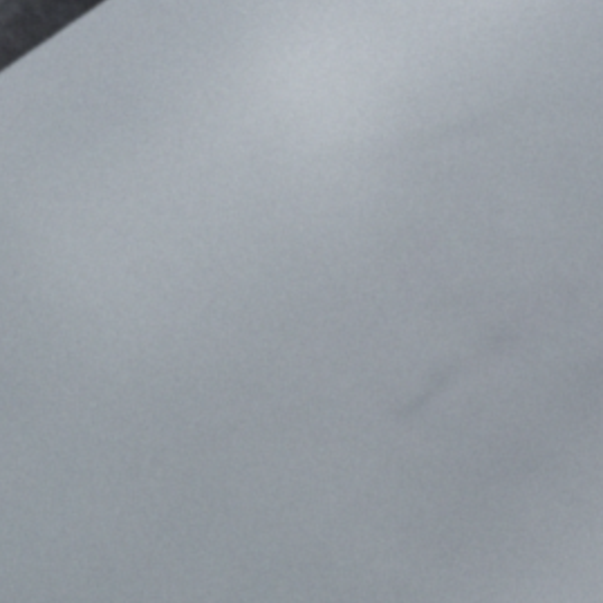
pixel (512, 601) z distance from camera:
10in.
pixel (34, 332) distance to camera:
13in.
pixel (362, 483) depth estimate:
11in.
distance pixel (34, 332) to pixel (23, 435):
2in.
depth reading for pixel (420, 489):
11in.
true distance pixel (532, 270) to pixel (115, 245):
7in.
straight-line distance pixel (362, 483) to pixel (420, 489):
1in.
